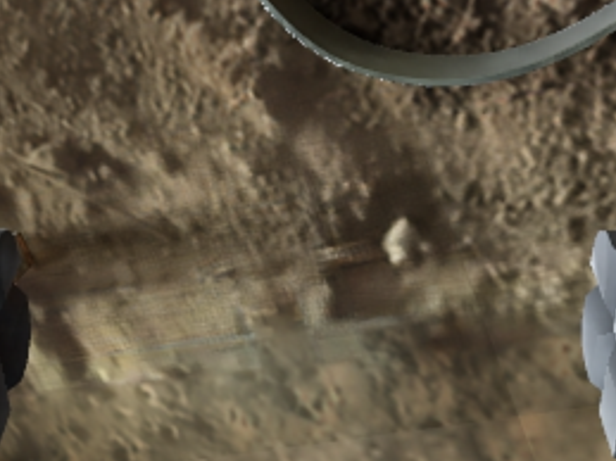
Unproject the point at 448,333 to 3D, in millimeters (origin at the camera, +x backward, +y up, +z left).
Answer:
(-471, -45, -61)

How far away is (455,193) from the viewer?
43.7 centimetres

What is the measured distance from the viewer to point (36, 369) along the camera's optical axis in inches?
21.46

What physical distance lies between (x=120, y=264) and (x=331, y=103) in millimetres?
134

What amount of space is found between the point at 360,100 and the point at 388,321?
104 millimetres

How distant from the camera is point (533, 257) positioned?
1.449 ft

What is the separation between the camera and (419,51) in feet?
1.353

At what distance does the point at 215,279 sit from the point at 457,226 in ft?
0.378

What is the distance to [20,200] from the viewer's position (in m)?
0.495

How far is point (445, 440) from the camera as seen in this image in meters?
0.501

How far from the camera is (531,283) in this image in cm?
44.8

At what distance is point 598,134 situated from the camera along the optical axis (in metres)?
0.409

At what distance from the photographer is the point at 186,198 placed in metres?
0.472

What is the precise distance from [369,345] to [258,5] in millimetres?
161

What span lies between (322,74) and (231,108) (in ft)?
0.140

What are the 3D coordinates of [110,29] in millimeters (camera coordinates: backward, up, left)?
(-442, 83, 81)

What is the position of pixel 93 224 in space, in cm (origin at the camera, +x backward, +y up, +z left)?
(-49.1, 0.3, 9.7)
